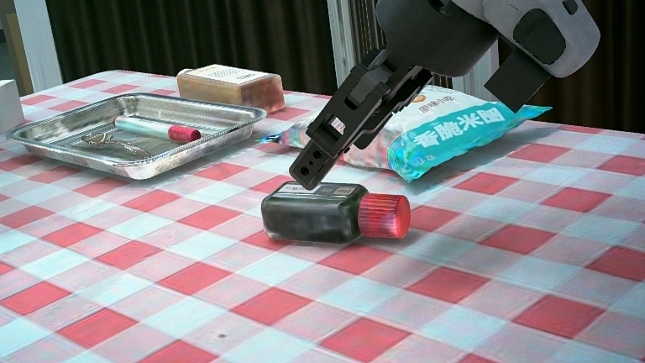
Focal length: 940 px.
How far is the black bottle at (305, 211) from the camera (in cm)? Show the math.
Real size: about 7.4 cm
Opposite edges: (261, 210), (357, 214)
Apparent size = sqrt((357 - 261)^2 + (214 - 210)^2) = 96 px
Distance from the camera = focal length * real size / apparent size = 940 * 7.4 / 96 = 72.5 cm
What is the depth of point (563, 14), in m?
0.542
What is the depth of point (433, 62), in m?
0.575
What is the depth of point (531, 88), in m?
0.540
